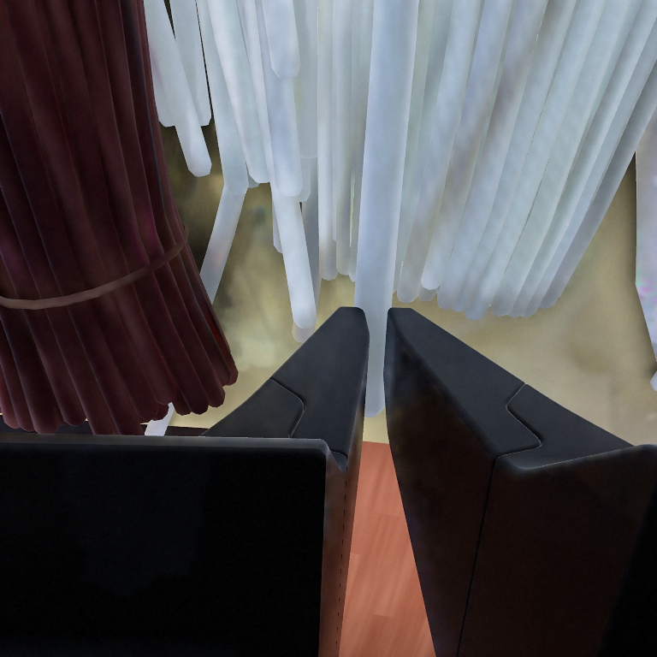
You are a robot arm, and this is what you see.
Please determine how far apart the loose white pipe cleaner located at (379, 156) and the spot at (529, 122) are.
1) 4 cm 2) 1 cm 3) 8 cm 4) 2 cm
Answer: 1) 4 cm
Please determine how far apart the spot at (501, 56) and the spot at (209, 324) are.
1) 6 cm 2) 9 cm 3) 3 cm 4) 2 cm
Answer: 2) 9 cm
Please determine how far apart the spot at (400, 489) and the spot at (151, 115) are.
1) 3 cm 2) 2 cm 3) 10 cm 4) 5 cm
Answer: 3) 10 cm
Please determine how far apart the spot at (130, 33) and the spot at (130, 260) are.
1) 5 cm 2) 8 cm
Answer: 1) 5 cm
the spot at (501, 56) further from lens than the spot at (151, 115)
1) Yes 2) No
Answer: 2) No
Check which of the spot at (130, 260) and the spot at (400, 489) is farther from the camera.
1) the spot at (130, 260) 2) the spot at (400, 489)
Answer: 1) the spot at (130, 260)
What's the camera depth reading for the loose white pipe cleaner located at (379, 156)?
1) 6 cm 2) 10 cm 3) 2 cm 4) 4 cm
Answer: 2) 10 cm
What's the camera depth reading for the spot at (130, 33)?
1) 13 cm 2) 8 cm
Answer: 1) 13 cm
